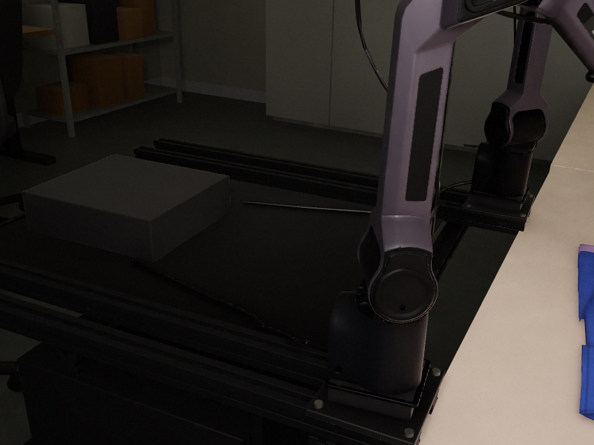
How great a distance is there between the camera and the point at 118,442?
108.1 centimetres

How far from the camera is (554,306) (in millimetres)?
882

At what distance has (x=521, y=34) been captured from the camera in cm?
102.7

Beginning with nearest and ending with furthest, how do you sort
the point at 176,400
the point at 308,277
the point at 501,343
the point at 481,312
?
the point at 501,343
the point at 481,312
the point at 308,277
the point at 176,400

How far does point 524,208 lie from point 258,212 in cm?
47.9

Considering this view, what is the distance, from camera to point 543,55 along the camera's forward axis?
1.033 metres

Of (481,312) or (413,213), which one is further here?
(481,312)

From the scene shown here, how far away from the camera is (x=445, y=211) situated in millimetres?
1160

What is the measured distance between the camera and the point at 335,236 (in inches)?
42.80

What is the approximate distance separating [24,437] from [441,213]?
124.6cm

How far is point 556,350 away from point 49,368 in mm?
809

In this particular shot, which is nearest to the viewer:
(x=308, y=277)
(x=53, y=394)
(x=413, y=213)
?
(x=413, y=213)

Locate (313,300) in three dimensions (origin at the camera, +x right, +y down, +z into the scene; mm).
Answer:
(23, 109, 897)

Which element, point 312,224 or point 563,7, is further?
point 312,224

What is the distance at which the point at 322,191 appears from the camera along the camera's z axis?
49.69 inches

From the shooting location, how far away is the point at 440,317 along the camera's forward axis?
2.241m

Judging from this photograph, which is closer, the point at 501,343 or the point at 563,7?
the point at 563,7

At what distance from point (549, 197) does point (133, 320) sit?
85.1 cm

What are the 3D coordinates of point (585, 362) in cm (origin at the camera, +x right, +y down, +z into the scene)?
(34.2, 16.7, 75.2)

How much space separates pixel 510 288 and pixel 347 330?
40.3 cm

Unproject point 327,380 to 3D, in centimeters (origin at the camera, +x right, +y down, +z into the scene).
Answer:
(3.1, 16.0, 64.6)

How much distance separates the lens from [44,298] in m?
0.889

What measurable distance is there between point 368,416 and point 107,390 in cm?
56.9
